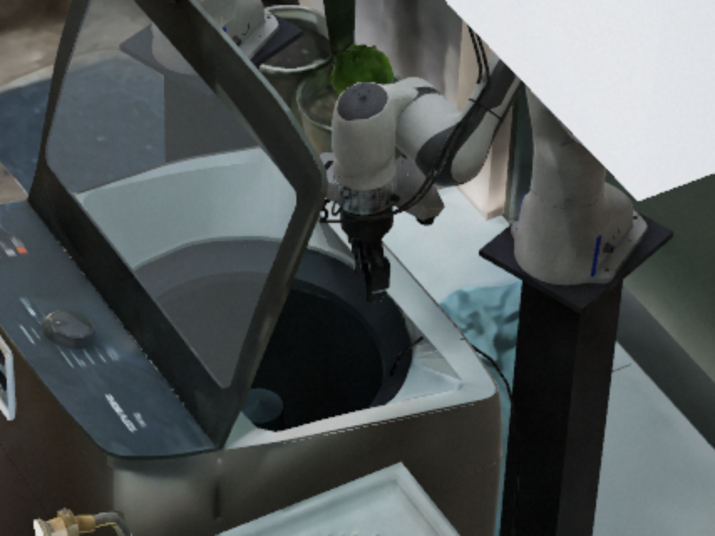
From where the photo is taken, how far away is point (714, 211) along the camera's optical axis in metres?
5.63

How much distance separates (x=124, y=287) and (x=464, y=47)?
5.827 feet

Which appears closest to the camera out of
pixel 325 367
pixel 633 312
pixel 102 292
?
pixel 102 292

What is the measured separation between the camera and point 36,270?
175.40 inches

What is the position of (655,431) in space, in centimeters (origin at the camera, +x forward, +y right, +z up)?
(574.4, 56.6, -31.0)

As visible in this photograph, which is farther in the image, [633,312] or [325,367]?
[633,312]

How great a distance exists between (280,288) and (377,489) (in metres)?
0.39

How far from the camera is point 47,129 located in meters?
4.52

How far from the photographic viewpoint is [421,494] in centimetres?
426.7

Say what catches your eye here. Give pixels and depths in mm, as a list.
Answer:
- washing machine lid [144,206]: 4314 mm
- grey dial [64,330]: 4319 mm

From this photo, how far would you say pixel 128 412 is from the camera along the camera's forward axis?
4.22 metres

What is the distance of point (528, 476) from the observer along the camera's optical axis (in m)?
4.99

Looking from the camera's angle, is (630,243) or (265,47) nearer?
(630,243)

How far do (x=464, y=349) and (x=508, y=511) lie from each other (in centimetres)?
63.4

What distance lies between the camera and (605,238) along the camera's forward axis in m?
4.60

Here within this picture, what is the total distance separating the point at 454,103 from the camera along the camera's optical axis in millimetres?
6237

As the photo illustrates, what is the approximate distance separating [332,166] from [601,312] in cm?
69.0

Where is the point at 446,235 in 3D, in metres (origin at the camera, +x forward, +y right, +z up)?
(6.139, 0.180, 0.066)
